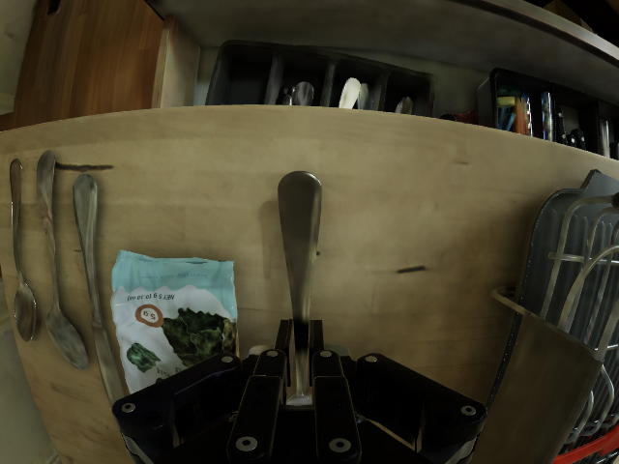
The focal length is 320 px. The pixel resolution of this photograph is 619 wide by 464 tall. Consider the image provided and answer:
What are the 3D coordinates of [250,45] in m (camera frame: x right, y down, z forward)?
(-0.068, -0.216, 0.327)

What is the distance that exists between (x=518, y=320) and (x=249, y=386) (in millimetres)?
194

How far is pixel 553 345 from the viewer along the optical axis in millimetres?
125

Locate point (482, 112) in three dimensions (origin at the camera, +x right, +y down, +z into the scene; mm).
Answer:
(231, -160, 368)

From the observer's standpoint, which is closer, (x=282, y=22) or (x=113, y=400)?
(x=113, y=400)

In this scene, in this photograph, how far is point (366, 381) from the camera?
4.70 inches

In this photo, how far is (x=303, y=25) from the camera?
315 mm

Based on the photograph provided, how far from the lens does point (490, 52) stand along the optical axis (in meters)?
0.31

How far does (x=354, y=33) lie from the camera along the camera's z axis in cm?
32.7

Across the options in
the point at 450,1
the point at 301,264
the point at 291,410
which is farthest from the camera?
the point at 450,1

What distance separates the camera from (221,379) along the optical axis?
0.379 ft

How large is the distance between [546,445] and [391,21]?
15.08 inches

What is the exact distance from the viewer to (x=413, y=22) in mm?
283

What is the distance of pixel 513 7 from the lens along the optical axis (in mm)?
212

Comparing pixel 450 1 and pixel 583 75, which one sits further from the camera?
pixel 583 75

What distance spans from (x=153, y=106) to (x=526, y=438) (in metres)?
0.40

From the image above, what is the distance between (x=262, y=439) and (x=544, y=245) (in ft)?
0.71
